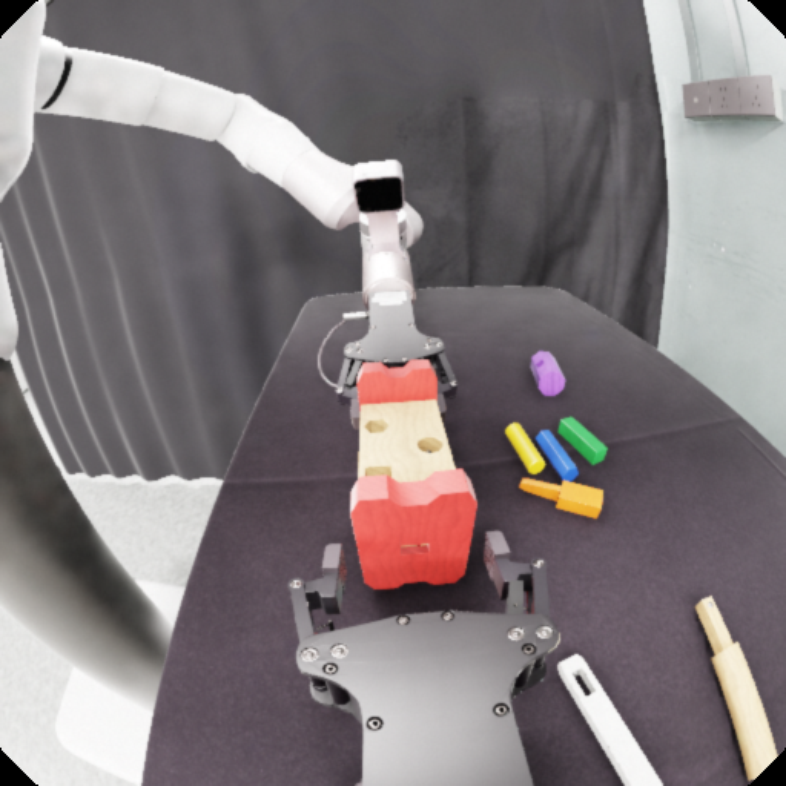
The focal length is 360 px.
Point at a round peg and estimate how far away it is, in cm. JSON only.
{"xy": [538, 462], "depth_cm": 27.3}
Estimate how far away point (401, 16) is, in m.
0.566
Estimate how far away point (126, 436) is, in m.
1.166
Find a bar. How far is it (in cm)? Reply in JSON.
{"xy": [608, 723], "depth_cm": 10.2}
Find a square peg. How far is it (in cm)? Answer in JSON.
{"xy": [593, 449], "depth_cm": 27.8}
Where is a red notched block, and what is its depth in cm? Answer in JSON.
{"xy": [381, 545], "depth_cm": 17.7}
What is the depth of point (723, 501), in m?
0.217
